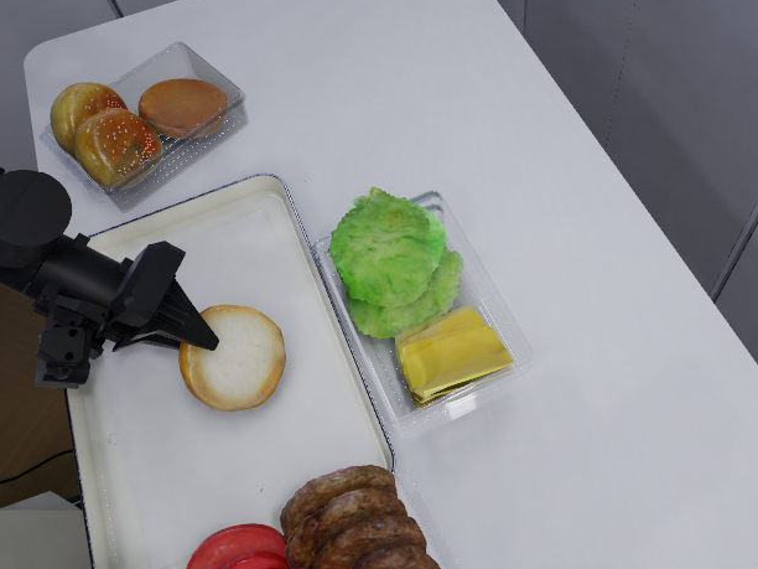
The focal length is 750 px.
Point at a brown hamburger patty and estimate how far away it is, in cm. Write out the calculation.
Location: (378, 505)
Edge pixels: (285, 552), (394, 494)
Apparent size = √((394 − 285)² + (552 − 494)²) = 123 px
Real size ≈ 9.0 cm
Distance from the camera = focal length × real size / apparent size = 750 × 9.0 / 123 = 54.9 cm
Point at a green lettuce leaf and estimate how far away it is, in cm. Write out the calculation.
Location: (375, 272)
Edge pixels: (350, 287), (424, 213)
Apparent size = √((424 − 350)² + (287 − 213)²) = 105 px
Real size ≈ 10.0 cm
Distance from the camera = focal length × real size / apparent size = 750 × 10.0 / 105 = 71.4 cm
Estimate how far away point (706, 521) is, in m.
0.617
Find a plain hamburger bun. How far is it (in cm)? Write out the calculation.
Location: (222, 382)
Edge pixels: (208, 406), (256, 310)
Apparent size = √((256 − 208)² + (406 − 310)²) = 107 px
Real size ≈ 9.5 cm
Distance from the camera = focal length × real size / apparent size = 750 × 9.5 / 107 = 66.6 cm
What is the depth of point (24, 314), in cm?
171.9
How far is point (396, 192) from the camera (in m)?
0.823
